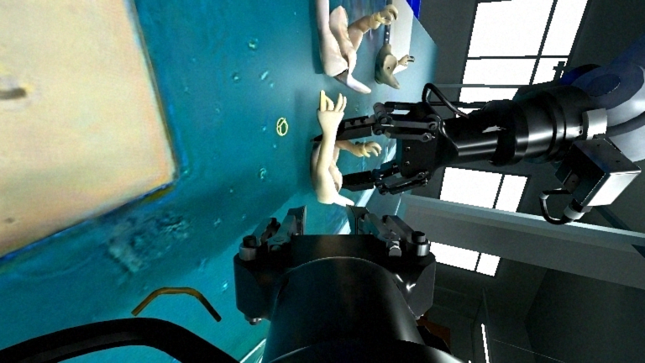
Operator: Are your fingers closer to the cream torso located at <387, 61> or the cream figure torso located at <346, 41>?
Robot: The cream figure torso
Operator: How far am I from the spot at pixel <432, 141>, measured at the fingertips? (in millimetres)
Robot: Approx. 127 mm
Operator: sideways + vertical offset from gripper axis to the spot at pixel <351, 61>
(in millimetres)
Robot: Right: 26 mm, up: 134 mm
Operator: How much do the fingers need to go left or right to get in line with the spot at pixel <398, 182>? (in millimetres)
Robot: Right: 82 mm
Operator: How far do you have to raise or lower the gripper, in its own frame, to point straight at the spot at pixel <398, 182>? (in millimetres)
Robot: Up: 11 mm
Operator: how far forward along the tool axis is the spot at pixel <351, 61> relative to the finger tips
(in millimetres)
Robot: Approx. 48 mm
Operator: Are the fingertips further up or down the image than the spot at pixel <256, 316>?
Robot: Up
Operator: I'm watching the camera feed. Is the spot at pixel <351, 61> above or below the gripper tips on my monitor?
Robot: Above
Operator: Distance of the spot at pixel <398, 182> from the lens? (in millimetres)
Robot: Approx. 290 mm
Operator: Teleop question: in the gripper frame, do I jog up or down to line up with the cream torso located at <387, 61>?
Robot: Up
